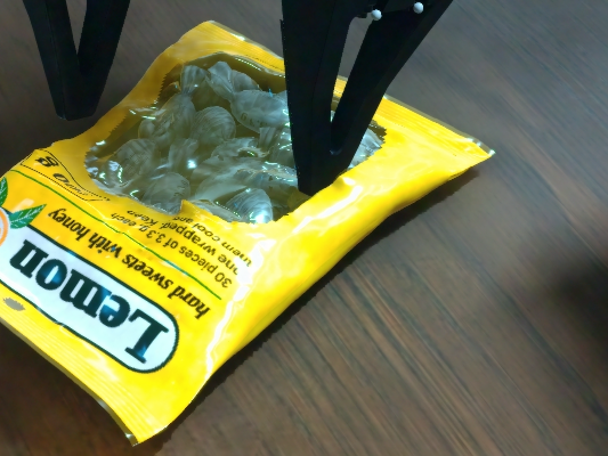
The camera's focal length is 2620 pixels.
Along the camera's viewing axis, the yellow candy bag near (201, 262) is 734 millimeters out.
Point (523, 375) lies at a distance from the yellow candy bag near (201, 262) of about 95 millimeters.
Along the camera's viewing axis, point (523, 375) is 724 millimeters out.
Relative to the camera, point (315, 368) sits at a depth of 739 millimeters.
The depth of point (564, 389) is 717 millimeters.
